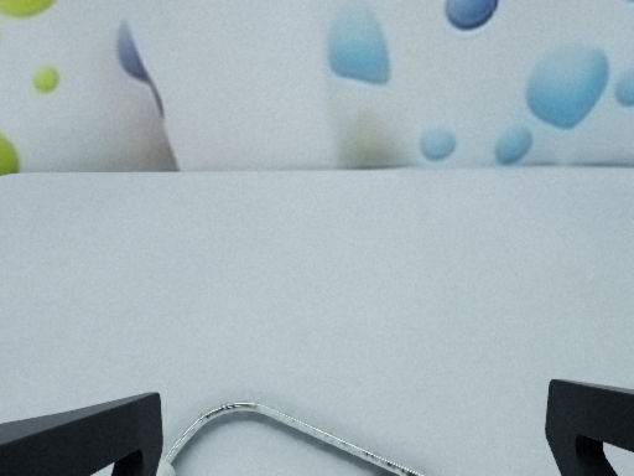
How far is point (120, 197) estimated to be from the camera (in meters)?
0.402

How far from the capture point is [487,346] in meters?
0.277

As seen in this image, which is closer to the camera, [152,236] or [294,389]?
[294,389]

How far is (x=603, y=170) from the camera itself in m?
0.424

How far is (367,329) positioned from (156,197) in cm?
19.5

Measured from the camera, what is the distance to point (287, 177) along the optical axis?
0.422m

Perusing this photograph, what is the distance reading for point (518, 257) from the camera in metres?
0.337

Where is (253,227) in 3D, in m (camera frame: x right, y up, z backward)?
(-0.042, 0.007, -0.368)

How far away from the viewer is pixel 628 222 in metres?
0.366

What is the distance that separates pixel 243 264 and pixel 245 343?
0.216 feet

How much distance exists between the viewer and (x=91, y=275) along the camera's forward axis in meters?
0.328

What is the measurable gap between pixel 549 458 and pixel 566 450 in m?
0.122

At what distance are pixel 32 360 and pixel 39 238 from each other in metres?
0.112

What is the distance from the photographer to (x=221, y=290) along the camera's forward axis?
31.5 centimetres

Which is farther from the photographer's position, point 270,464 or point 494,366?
point 494,366

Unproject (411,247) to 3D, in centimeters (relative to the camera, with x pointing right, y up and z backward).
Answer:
(5.8, -0.6, -34.7)

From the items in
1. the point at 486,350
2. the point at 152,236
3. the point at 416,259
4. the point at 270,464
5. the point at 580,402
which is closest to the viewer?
the point at 580,402
